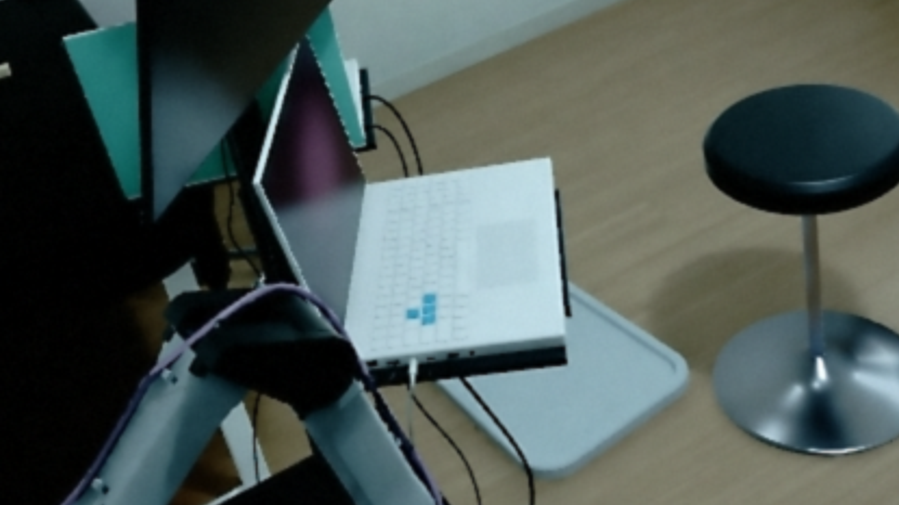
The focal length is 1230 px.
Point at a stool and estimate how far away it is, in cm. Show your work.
Location: (845, 384)
Edges: (808, 84), (825, 454)
Apparent span = √((825 − 808)² + (454 − 84)²) = 370 px
Real span ≈ 65.0 cm
Distance = focal length × real span / apparent span = 1230 × 65.0 / 370 = 216.1 cm
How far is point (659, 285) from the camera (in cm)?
263.2
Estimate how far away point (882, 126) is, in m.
1.980
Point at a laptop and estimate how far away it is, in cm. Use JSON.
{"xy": [486, 285], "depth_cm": 141.3}
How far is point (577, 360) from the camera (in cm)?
245.8
